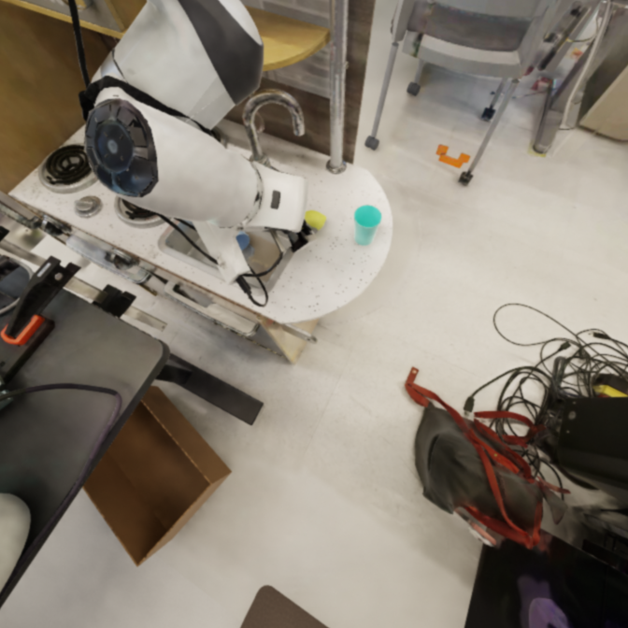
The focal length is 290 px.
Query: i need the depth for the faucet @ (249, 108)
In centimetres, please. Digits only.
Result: 44.0
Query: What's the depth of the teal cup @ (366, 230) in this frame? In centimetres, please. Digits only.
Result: 49.6
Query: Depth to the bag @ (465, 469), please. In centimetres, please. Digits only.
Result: 63.2
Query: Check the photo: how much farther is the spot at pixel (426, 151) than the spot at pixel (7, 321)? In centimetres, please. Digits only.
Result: 97.1
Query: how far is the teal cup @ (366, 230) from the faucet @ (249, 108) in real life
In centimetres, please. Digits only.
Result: 26.5
